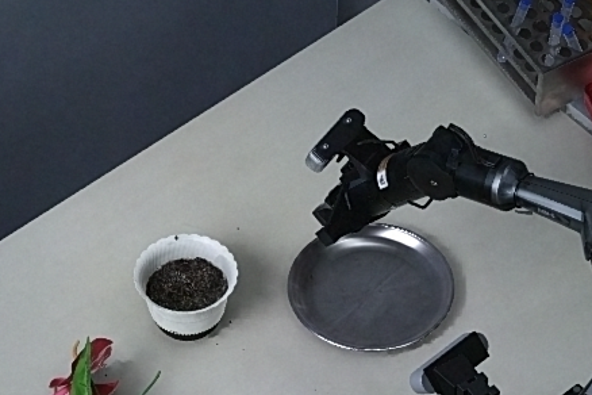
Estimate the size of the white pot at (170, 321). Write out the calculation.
Physical size ~ 12.1 cm
Edge pixels: (162, 328), (201, 236)
Apparent size = sqrt((201 - 162)**2 + (328 - 236)**2) = 100 px
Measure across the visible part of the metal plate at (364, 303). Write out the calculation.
Physical size ~ 20.3 cm
Edge pixels: (292, 309), (451, 268)
Apparent size = sqrt((451 - 292)**2 + (309 - 268)**2) = 164 px
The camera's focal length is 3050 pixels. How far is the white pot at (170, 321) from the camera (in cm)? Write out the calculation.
Distance = focal length * physical size / apparent size = 3050 * 12.1 / 100 = 369.1 cm
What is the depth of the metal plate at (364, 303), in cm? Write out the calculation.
Distance = focal length * physical size / apparent size = 3050 * 20.3 / 164 = 377.5 cm
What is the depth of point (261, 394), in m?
3.616
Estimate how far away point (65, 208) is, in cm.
381.1
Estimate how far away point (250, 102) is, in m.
3.917
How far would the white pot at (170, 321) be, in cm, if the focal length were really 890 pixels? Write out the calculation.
Distance = focal length * physical size / apparent size = 890 * 12.1 / 100 = 107.7 cm
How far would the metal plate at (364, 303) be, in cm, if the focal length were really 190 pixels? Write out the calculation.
Distance = focal length * physical size / apparent size = 190 * 20.3 / 164 = 23.5 cm
